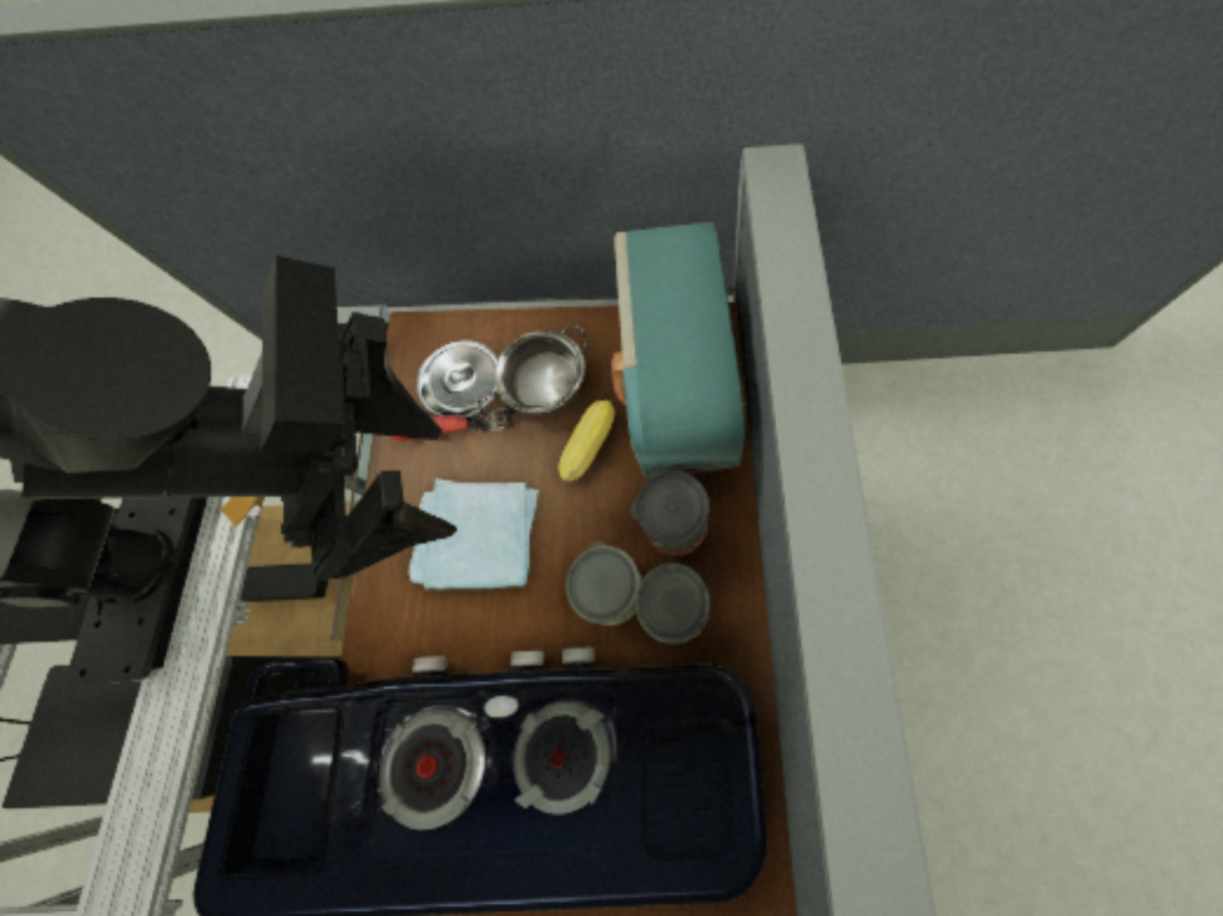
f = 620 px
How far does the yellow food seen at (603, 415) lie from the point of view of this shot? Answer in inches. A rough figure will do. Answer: 25 inches
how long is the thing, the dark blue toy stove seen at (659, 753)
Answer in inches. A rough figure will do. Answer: 17 inches
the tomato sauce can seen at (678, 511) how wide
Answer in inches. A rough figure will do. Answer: 3 inches
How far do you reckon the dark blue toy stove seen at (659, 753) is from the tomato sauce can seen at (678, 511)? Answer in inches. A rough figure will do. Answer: 7 inches
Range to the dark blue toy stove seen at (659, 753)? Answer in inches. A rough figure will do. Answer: 19 inches
